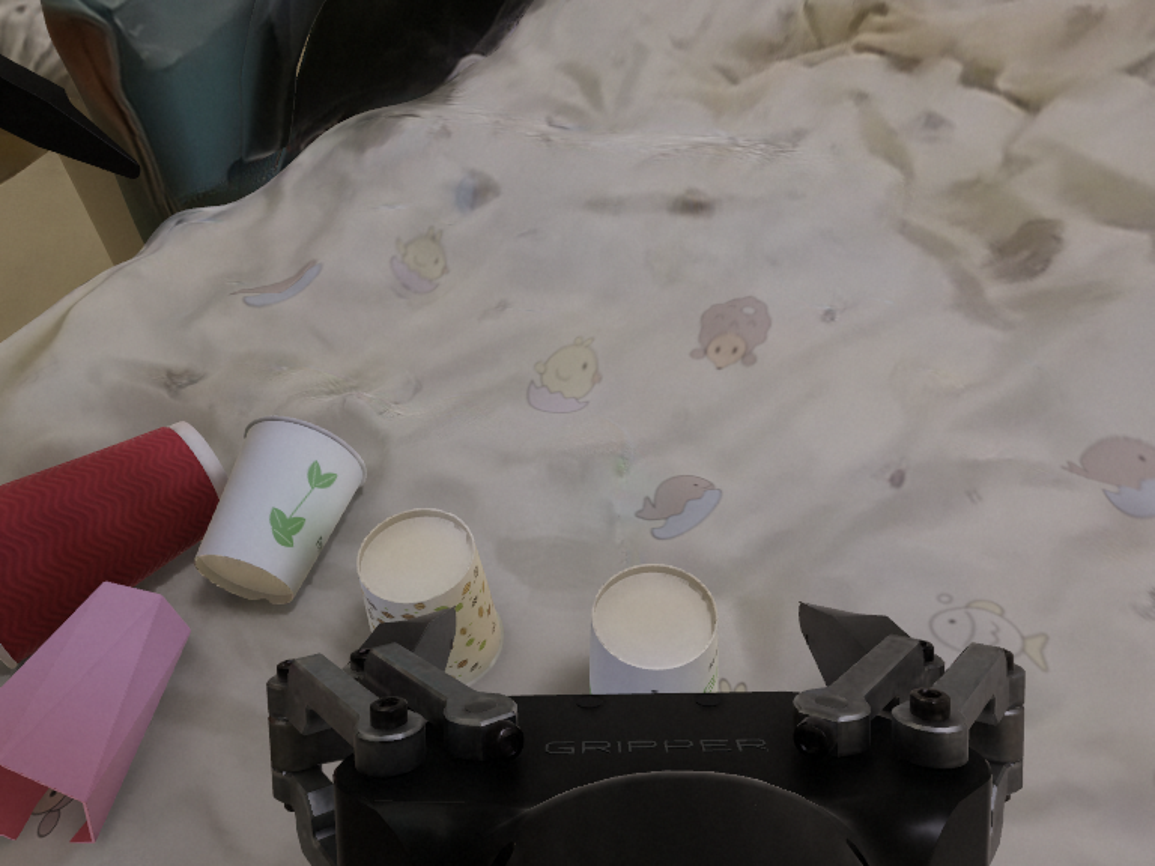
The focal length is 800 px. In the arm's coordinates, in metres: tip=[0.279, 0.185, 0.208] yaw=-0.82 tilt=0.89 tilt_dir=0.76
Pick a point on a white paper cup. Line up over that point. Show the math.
White paper cup: at (297, 483)
Going straight down, the gripper lands at: (622, 830)
Gap right in the picture ≈ -0.163 m
Gap up in the picture ≈ 0.154 m
Picture right, in the arm's axes = (cos(yaw), sin(yaw)) = (cos(-0.82), sin(-0.82)) = (0.682, -0.731)
Picture up, in the arm's axes = (-sin(yaw), cos(yaw)) = (0.731, 0.682)
Move = gap right × picture right + gap up × picture up = -0.163 × (0.682, -0.731) + 0.154 × (0.731, 0.682) = (0.001, 0.224) m
Goal = tip + move = (0.279, 0.185) + (0.001, 0.224) = (0.280, 0.409) m
Distance to move = √(0.001² + 0.224²) = 0.224 m
Already lined up (within 0.02 m)? 0.224 ≥ 0.02, so no
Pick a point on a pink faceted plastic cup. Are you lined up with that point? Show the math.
Pink faceted plastic cup: at (110, 657)
Going straight down, the gripper lands at: (622, 830)
Gap right in the picture ≈ -0.223 m
Gap up in the picture ≈ 0.055 m
Picture right, in the arm's axes = (cos(yaw), sin(yaw)) = (cos(-0.82), sin(-0.82)) = (0.682, -0.731)
Picture up, in the arm's axes = (-sin(yaw), cos(yaw)) = (0.731, 0.682)
Move = gap right × picture right + gap up × picture up = -0.223 × (0.682, -0.731) + 0.055 × (0.731, 0.682) = (-0.112, 0.201) m
Goal = tip + move = (0.279, 0.185) + (-0.112, 0.201) = (0.167, 0.386) m
Distance to move = √((-0.112)² + 0.201²) = 0.230 m
Lined up (within 0.02 m)? 0.230 ≥ 0.02, so no
